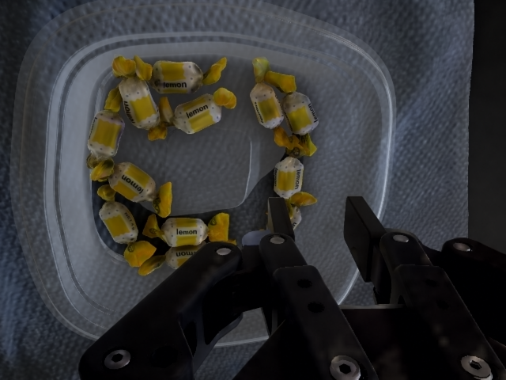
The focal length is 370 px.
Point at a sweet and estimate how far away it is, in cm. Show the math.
Location: (124, 175)
Edges: (99, 163), (171, 202)
Size in the image = √((171 - 99)² + (202 - 163)²) = 82 px
Real size ≈ 4.3 cm
Depth = focal length · real size / size in the image = 370 · 4.3 / 82 = 19.4 cm
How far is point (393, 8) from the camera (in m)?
0.207
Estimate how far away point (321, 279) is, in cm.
9.7
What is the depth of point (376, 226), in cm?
13.9
